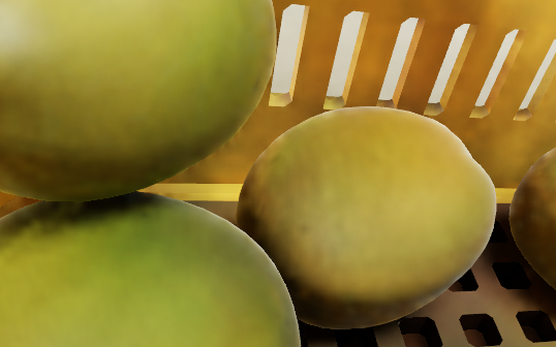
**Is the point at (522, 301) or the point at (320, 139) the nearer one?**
The point at (320, 139)

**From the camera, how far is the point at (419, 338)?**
~167 millimetres

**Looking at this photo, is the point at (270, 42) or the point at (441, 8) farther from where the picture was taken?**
The point at (441, 8)

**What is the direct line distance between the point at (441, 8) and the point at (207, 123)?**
~85 millimetres

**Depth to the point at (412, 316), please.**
~162 millimetres

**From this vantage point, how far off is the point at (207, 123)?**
~102 millimetres

